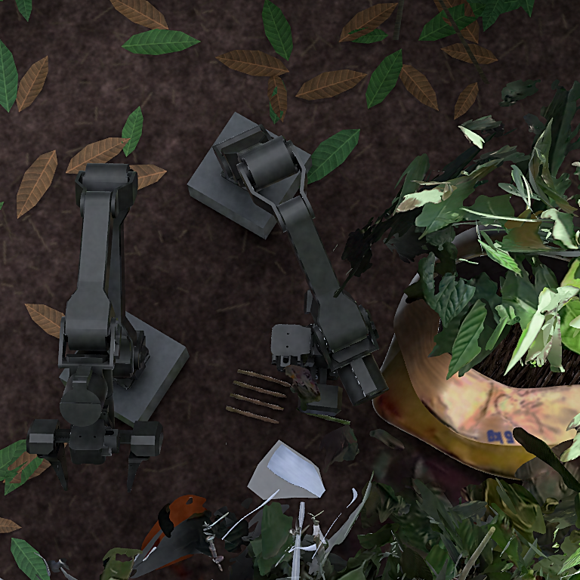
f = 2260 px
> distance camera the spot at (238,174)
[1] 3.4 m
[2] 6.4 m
1
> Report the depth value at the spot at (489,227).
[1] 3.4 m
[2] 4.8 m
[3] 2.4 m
1
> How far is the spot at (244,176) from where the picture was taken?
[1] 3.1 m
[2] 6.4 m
1
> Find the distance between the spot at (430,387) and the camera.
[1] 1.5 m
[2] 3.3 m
2
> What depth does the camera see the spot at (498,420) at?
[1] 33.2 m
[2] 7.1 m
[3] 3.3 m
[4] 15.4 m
3
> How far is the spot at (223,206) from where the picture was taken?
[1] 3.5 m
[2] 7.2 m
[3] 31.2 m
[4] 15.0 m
1
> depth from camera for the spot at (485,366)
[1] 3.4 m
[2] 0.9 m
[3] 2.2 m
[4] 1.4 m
1
